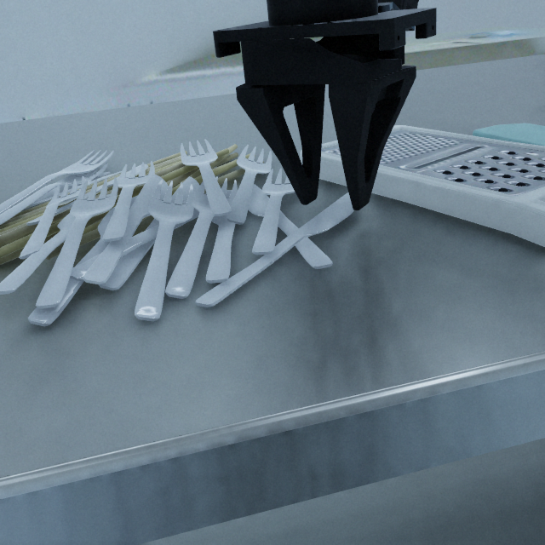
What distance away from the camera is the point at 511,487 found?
0.933 m

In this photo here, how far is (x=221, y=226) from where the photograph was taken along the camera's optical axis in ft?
1.222

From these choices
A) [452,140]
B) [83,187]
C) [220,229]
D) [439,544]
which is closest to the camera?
[220,229]

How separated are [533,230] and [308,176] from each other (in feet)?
0.426

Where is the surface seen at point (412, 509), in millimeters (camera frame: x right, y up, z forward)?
(202, -342, 911)

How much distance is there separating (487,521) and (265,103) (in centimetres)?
76.3

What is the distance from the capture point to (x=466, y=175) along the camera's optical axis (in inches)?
14.90

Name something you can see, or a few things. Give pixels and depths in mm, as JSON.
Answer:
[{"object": "white fork", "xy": [31, 247], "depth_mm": 325}, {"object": "white knife", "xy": [344, 211], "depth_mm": 371}]

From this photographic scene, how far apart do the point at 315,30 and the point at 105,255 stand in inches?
5.97

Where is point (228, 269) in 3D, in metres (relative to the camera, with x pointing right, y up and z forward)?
(-0.021, 0.001, 0.309)

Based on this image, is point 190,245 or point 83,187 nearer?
point 190,245

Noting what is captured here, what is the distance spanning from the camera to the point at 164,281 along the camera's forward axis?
0.301 metres

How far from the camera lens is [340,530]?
888 millimetres

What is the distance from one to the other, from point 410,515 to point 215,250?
709 mm

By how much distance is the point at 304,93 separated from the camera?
359mm

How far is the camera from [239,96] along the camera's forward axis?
13.24 inches

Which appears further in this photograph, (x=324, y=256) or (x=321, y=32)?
(x=324, y=256)

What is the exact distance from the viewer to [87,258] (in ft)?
1.072
